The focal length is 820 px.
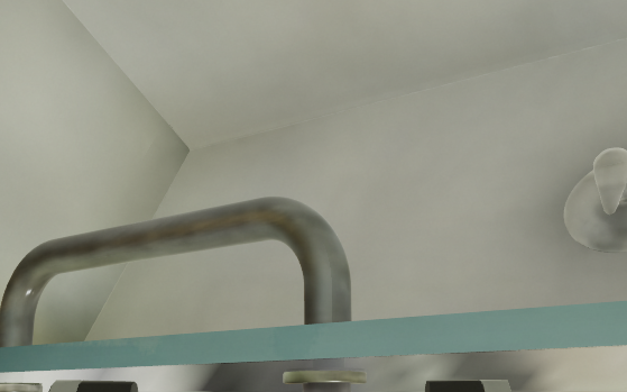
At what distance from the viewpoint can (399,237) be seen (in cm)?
130.5

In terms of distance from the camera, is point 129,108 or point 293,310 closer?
point 293,310

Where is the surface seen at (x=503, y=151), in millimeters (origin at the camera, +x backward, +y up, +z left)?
(-1316, 72, -304)

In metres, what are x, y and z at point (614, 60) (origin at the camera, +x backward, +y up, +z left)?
(-1.325, 0.219, -0.484)

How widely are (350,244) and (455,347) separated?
1163mm

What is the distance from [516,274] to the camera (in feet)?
3.681

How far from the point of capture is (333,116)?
5.494 ft

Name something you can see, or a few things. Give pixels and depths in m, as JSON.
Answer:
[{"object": "glass shower door", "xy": [528, 361], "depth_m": 0.232}]

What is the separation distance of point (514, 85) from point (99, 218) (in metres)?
0.856

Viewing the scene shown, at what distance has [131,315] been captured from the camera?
156.6cm

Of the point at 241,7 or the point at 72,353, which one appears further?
the point at 241,7

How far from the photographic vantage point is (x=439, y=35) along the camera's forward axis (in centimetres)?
145.7

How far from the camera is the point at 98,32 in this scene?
1.715m

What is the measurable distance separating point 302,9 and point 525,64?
41.4 centimetres

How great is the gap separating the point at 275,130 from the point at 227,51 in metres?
0.213

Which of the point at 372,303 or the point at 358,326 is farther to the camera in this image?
the point at 372,303

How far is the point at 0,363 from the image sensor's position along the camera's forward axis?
307mm

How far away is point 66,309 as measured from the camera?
5.144 ft
